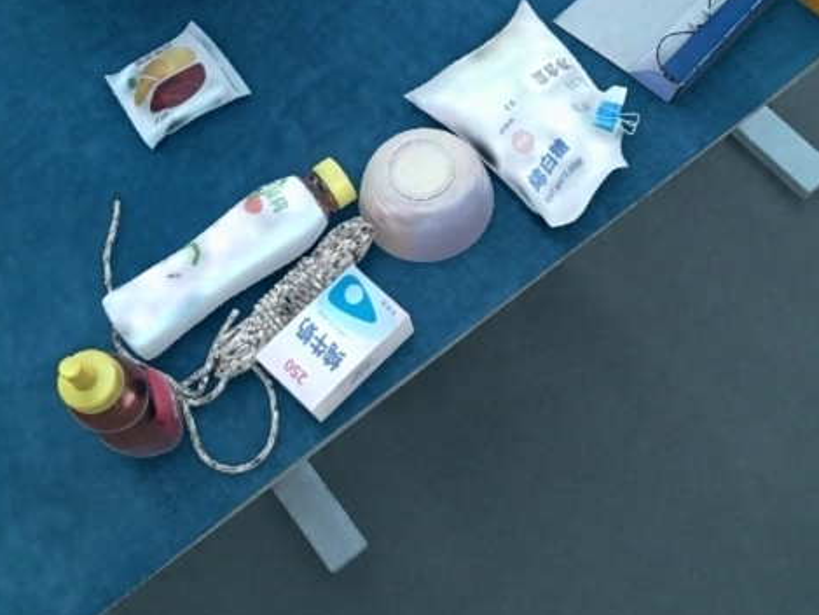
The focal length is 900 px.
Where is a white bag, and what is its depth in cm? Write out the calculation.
Location: (536, 131)
Edge pixels: (485, 164), (577, 61)
Size in pixels = sqrt((577 - 485)^2 + (164 - 61)^2) = 138 px
Actual size: about 11.8 cm
Distance = focal length * actual size / size in pixels = 900 * 11.8 / 138 = 77.0 cm
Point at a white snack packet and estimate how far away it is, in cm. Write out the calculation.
Location: (165, 98)
Edge pixels: (129, 115), (223, 55)
Size in pixels = sqrt((223 - 129)^2 + (115 - 55)^2) = 112 px
Actual size: about 10.2 cm
Distance = focal length * actual size / size in pixels = 900 * 10.2 / 112 = 82.0 cm
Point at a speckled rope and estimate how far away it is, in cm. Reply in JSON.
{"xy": [334, 255], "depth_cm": 72.4}
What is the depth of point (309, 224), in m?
0.72
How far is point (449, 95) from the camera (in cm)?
77.4
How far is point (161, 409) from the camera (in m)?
0.66
